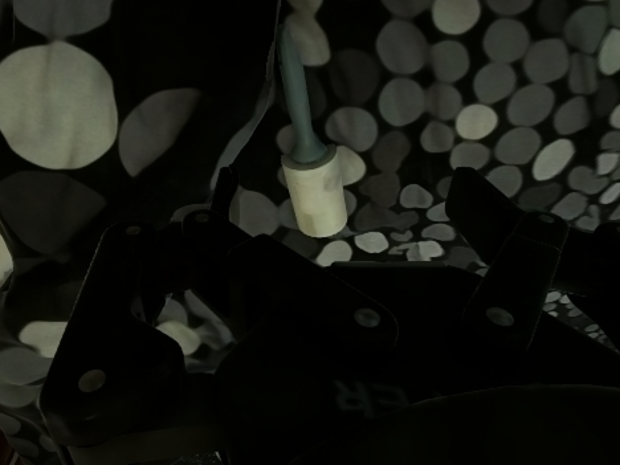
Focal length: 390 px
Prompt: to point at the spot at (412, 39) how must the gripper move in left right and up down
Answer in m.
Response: right 0.111, up 0.029

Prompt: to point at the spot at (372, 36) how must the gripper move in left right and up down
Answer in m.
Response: right 0.072, up 0.032

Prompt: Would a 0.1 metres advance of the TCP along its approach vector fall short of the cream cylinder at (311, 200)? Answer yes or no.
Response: yes

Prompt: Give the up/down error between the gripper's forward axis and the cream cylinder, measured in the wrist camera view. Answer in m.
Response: down 0.132

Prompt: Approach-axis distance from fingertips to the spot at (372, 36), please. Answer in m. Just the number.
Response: 0.250

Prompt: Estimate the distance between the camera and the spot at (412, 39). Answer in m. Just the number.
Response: 0.375

